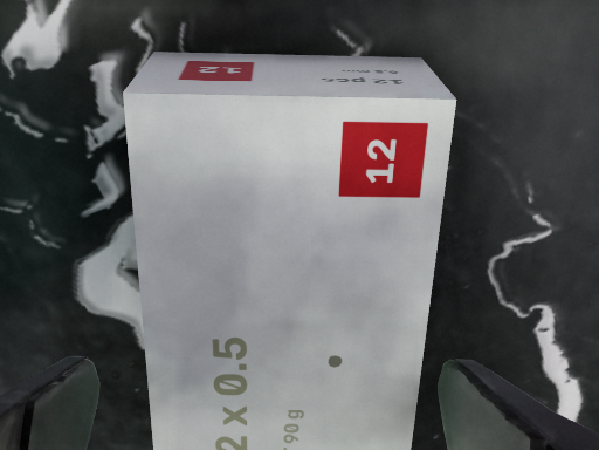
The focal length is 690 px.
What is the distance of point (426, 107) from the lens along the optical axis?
116 mm

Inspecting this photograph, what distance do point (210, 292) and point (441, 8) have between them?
0.074m

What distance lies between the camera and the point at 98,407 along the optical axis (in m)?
0.183

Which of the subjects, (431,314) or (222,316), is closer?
(222,316)

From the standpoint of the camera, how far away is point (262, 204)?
0.123 metres

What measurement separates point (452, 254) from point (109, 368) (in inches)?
3.60

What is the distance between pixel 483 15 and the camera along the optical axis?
0.462 feet

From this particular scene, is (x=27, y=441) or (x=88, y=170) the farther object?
(x=88, y=170)

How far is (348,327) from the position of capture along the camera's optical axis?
0.443ft

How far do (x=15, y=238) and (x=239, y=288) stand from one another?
63 mm

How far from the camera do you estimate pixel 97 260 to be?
0.536ft

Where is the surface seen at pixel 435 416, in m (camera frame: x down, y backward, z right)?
(0.052, -0.187, 0.037)

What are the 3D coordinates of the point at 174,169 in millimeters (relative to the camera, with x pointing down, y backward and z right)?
(-10, -119, -22)

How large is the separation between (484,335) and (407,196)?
2.70 inches

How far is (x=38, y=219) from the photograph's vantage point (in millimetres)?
158

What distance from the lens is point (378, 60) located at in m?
0.140

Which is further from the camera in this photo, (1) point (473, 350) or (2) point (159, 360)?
(1) point (473, 350)
